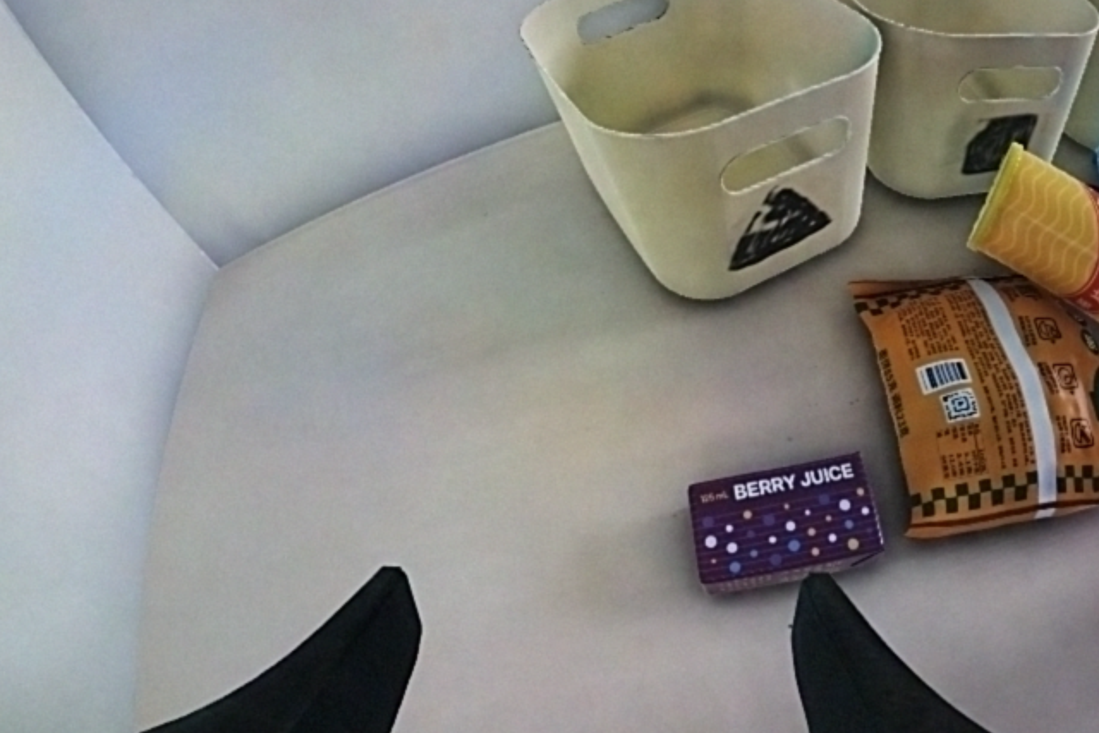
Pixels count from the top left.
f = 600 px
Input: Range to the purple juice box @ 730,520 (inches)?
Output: 10.8
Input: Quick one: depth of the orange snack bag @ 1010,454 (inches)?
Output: 10.0
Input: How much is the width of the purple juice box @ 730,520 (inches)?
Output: 2.2
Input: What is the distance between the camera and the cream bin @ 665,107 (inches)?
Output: 19.5
